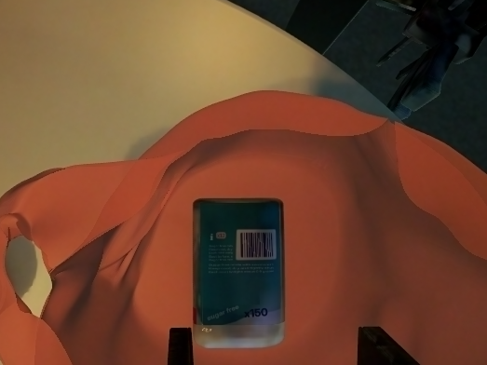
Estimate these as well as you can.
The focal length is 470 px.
Q1. Tell me how far into the scene the surface at 199,246 sits, measured from the camera. Reply in plain English.
A1. Somewhere near 29.0 cm.

Q2. Tell the distance of the fingers tips to the surface at 23,77. Reply in plain English.
A2. The surface at 23,77 is 26.5 cm away.

Q3. whats the distance to the surface at 32,267 from the gripper fingers
Reply in plain English.
A3. 22.0 cm in a straight line.

Q4. alignment move for the surface at 199,246? Reply in plain English.
A4. 1.8 cm left and 0.5 cm up, roughly.

